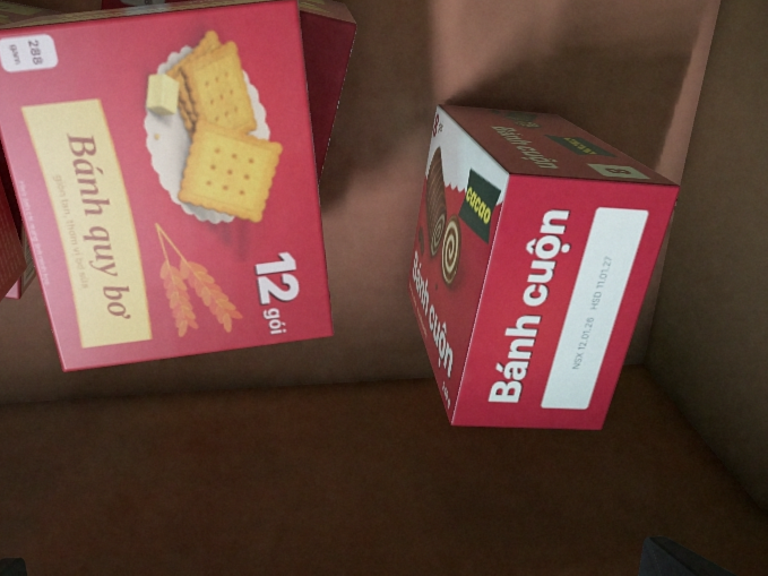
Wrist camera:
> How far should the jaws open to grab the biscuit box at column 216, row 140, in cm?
9.1 centimeters
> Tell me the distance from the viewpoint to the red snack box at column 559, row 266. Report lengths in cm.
24.4 centimeters
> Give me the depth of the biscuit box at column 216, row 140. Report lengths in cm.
21.6 centimeters
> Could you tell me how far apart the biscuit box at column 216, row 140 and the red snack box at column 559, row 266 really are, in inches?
4.8 inches
